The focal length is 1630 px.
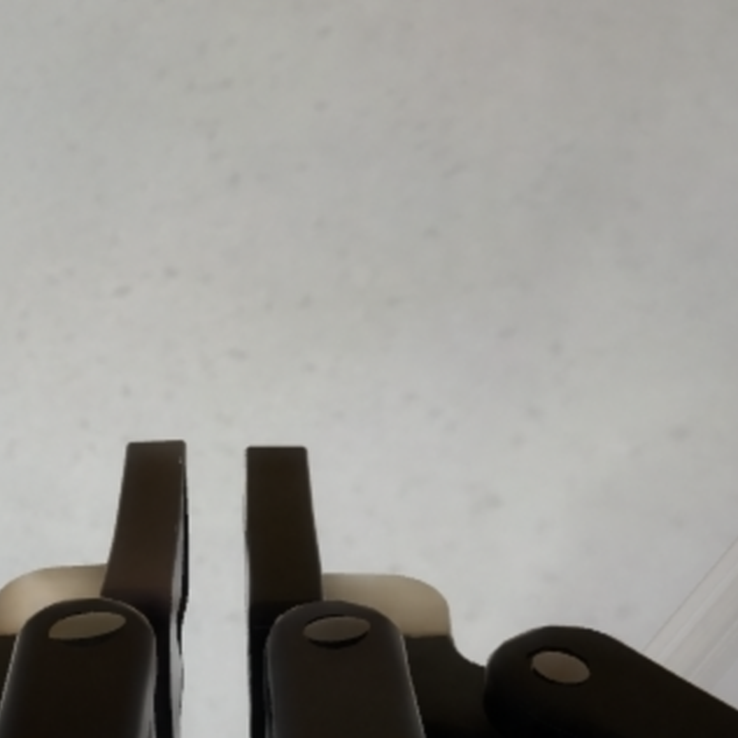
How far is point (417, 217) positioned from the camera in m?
0.475

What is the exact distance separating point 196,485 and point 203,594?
31 millimetres

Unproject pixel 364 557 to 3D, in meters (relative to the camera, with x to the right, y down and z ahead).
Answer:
(-0.001, 0.052, 0.454)

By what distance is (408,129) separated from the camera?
0.482 metres

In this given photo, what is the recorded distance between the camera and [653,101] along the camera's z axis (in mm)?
474

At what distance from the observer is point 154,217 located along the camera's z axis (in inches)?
19.12

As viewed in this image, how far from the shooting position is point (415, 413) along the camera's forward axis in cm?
46.1

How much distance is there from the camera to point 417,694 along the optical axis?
14.3 centimetres

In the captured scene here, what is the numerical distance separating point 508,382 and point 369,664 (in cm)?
32.6

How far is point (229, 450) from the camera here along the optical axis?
466mm

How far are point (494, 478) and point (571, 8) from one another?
141mm

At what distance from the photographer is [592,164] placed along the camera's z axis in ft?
1.548

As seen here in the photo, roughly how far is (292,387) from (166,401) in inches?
1.46

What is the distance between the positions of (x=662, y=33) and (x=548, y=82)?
0.035 m

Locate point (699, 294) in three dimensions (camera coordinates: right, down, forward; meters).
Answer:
(0.091, -0.020, 0.459)

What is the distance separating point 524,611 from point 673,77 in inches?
6.21

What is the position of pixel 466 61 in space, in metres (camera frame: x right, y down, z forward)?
(0.028, -0.090, 0.484)

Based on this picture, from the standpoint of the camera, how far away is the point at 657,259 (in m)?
0.463
